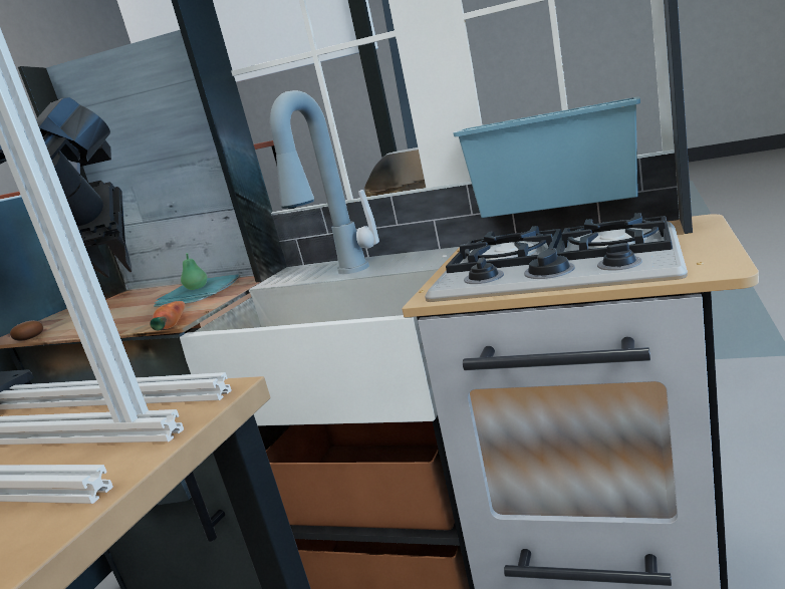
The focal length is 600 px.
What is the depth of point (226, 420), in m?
0.55
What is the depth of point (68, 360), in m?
0.92
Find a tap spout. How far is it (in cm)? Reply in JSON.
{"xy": [292, 183], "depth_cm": 82.1}
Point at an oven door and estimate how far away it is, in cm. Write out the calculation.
Location: (572, 514)
Edge pixels: (453, 492), (713, 475)
Span in pixels = √((713 - 453)² + (492 - 475)²) = 261 px
Physical span ≈ 31.5 cm
Depth = focal length · physical span / span in pixels = 600 · 31.5 / 261 = 72.4 cm
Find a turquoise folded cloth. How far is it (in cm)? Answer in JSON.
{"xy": [178, 295], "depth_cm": 97.5}
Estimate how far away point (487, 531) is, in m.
0.80
